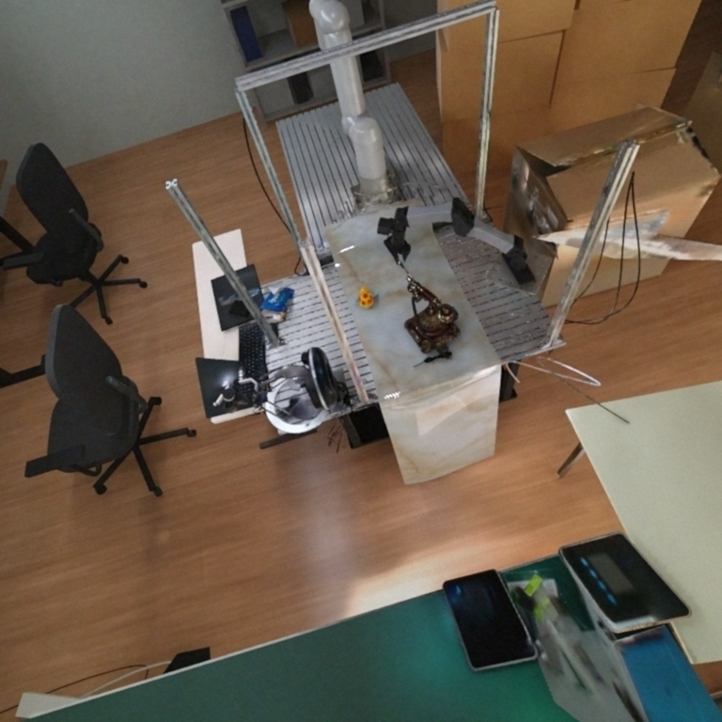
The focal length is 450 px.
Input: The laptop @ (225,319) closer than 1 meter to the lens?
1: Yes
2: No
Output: 2
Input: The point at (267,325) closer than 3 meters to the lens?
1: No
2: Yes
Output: 2
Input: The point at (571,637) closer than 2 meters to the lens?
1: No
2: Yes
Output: 2
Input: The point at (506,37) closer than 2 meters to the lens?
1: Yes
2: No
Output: 2
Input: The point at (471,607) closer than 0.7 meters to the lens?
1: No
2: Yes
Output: 1
